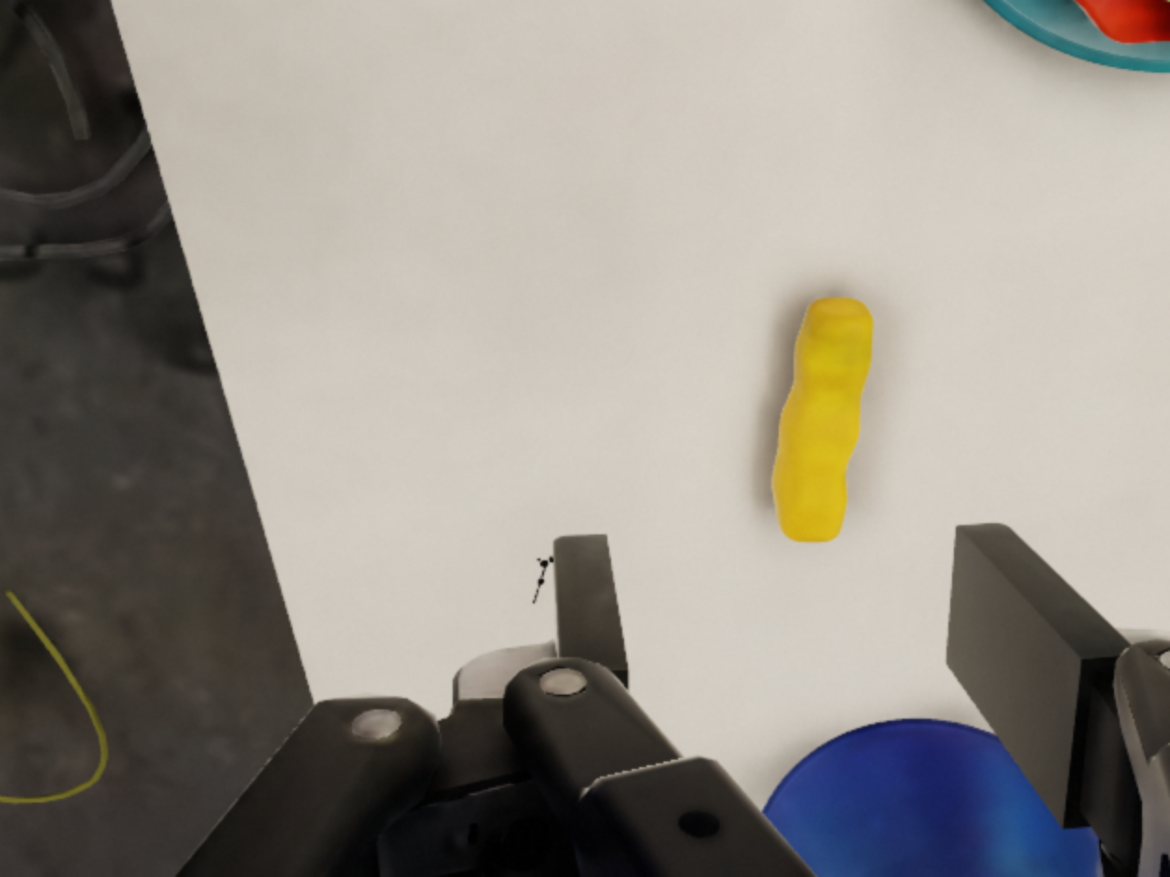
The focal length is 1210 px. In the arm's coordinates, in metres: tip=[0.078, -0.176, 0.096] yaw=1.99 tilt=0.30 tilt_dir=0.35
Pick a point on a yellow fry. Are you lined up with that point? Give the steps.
Yellow fry: at (839, 345)
Spot straight below the gripper: (704, 311)
Offset right in the image ≈ 0.024 m
Offset up in the image ≈ -0.001 m
Image right, in the arm's axes = (cos(yaw), sin(yaw)) = (cos(1.99), sin(1.99)) = (-0.407, 0.913)
Image up, in the arm's axes = (-sin(yaw), cos(yaw)) = (-0.913, -0.407)
Move = offset right × image right + offset up × image up = 0.024 × (-0.407, 0.913) + (-0.001) × (-0.913, -0.407) = (-0.009, 0.022) m
New position = tip + move = (0.078, -0.176) + (-0.009, 0.022) = (0.069, -0.154) m
Length of the move = √((-0.009)² + 0.022²) = 0.024 m
Lined up (within 0.02 m)? 0.024 ≥ 0.02, so no
